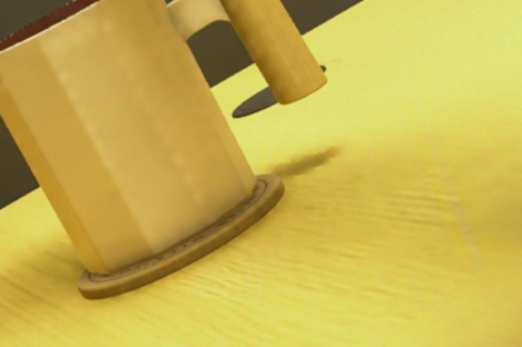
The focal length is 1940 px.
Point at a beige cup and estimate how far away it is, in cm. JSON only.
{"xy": [63, 92], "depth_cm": 77.4}
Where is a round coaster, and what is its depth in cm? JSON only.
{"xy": [258, 199], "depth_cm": 79.4}
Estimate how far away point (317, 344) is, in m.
0.588
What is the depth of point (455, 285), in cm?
57.4
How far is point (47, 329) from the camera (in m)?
0.791
